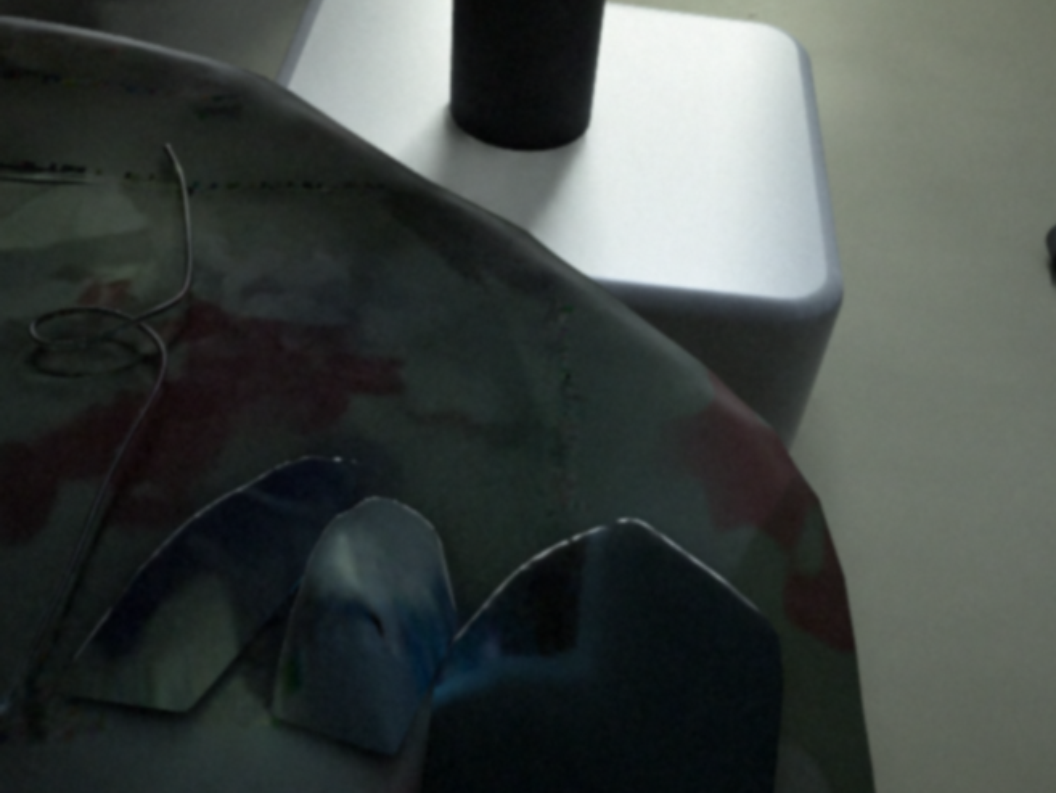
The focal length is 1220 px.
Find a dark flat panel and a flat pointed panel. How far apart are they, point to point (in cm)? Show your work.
Dark flat panel: at (574, 692), depth ≈ 48.5 cm
Flat pointed panel: at (180, 640), depth ≈ 48.3 cm
Difference in the image plane ≈ 15.7 cm
Depth difference = 48.5 - 48.3 = 0.2 cm
Total distance = √(difference in the image plane² + depth difference²) = √(15.7² + 0.2²) = 15.7 cm
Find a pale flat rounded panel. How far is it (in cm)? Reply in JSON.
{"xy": [365, 676], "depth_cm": 47.9}
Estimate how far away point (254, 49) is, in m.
1.599
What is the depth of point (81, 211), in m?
0.667
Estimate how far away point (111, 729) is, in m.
0.469
